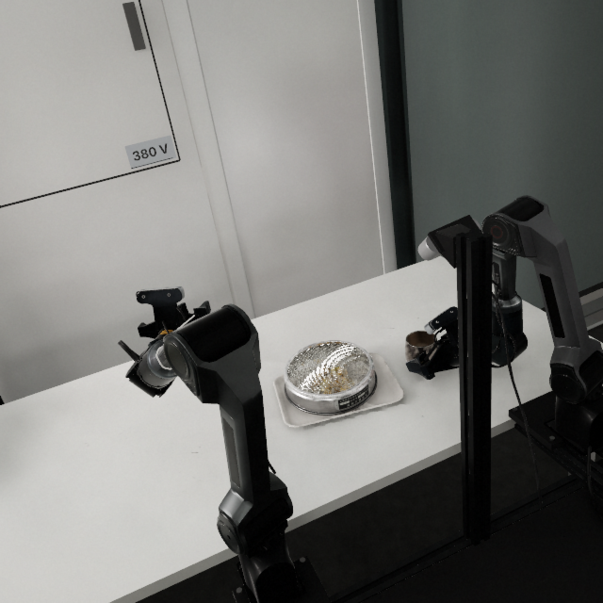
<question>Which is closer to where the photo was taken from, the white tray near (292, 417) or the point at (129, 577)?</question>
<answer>The point at (129, 577).</answer>
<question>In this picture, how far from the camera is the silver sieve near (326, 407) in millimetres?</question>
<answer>1180 mm.</answer>
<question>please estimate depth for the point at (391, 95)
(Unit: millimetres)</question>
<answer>2018 mm.</answer>
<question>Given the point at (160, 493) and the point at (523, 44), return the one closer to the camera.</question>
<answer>The point at (160, 493).</answer>
